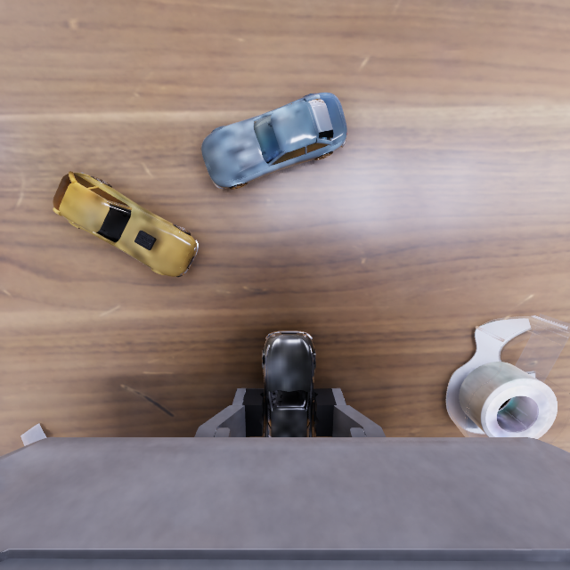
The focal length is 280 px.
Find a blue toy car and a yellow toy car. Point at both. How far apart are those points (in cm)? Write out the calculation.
Blue toy car: pixel (312, 124), depth ≈ 12.7 cm
Yellow toy car: pixel (150, 231), depth ≈ 14.3 cm
Offset in the image plane ≈ 9.4 cm
Depth offset = 14.3 - 12.7 = 1.6 cm
Distance = √(offset in the image plane² + depth offset²) = √(9.4² + 1.6²) = 9.5 cm
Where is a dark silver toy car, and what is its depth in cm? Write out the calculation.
Location: (297, 396)
Edge pixels: (263, 383), (313, 383)
Span in the image = 313 - 263 = 50 px
Physical span ≈ 2.6 cm
Depth = focal length · physical span / span in the image = 280 · 2.6 / 50 = 14.6 cm
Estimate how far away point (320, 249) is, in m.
0.158
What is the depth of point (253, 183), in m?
0.151
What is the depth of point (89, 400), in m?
0.176
